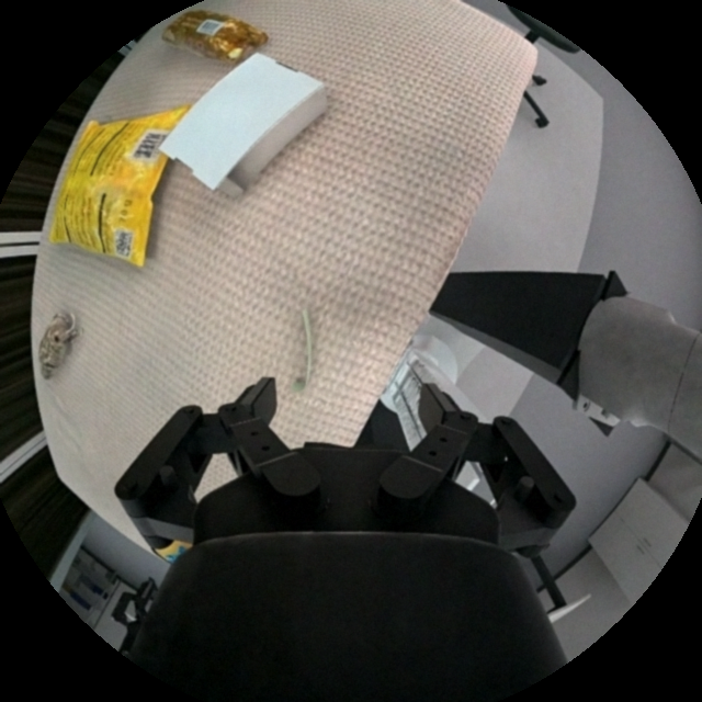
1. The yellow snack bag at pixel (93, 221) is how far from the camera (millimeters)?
It's roughly 145 millimeters from the lens.
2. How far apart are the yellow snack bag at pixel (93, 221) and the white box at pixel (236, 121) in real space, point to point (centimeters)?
It's about 17.1 centimeters.
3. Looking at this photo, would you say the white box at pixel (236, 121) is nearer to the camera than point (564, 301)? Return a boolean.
True
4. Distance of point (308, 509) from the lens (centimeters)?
Around 5.4 centimeters.
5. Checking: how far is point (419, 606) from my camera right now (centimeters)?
Close to 1.6 centimeters.
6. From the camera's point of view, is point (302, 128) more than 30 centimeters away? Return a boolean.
False
